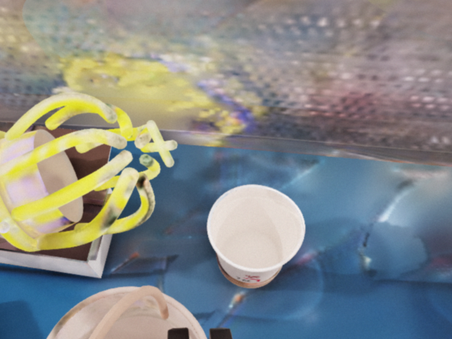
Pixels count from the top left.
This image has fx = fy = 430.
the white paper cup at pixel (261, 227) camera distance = 0.375 m
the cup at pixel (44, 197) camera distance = 0.292 m
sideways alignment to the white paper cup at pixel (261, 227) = 0.068 m to the right
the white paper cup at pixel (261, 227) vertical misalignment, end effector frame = 0.042 m down
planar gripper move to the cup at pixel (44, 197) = 0.096 m to the left; 0.013 m up
